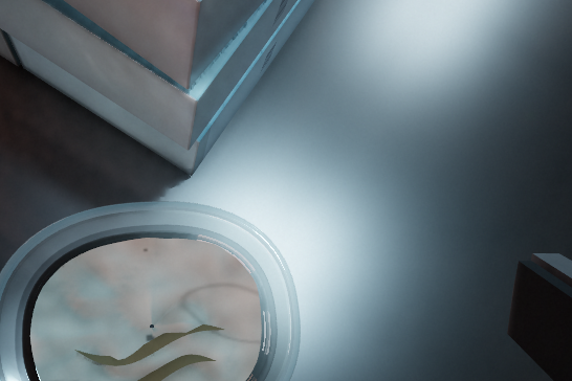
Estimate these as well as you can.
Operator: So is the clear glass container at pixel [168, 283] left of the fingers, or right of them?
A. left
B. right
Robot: A
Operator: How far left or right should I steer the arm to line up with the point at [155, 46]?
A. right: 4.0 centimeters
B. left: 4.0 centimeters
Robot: B
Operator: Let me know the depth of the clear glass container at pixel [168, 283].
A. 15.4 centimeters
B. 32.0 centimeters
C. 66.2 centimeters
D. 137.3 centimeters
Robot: B
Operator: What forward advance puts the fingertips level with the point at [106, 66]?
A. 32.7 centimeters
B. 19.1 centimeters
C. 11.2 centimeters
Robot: B
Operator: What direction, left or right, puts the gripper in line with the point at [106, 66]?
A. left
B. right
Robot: A
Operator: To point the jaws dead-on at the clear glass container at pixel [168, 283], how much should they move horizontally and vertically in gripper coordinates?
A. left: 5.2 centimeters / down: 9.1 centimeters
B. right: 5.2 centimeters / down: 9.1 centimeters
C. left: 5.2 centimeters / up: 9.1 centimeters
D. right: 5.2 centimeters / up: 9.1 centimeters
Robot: A
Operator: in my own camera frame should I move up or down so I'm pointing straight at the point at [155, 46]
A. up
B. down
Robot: A
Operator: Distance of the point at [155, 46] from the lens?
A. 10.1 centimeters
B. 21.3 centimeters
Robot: B
